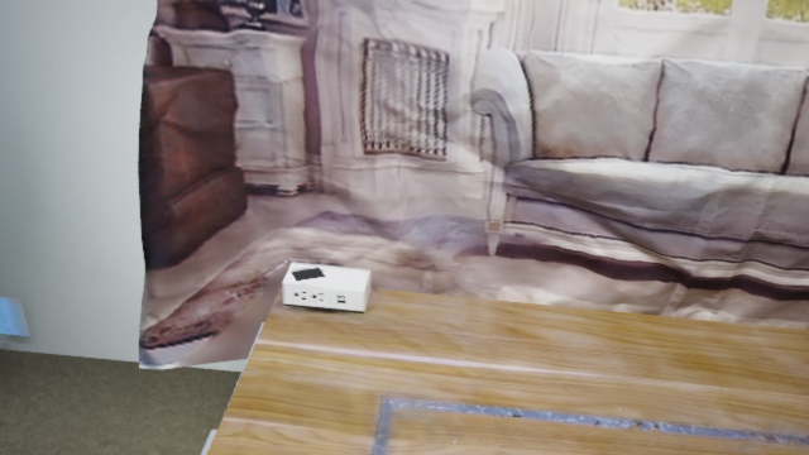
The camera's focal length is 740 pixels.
<question>Test: the white box at column 310, row 281 width greater than 0.2 m?</question>
<answer>No.</answer>
<question>real length of the white box at column 310, row 281?</question>
<answer>0.15 m.</answer>
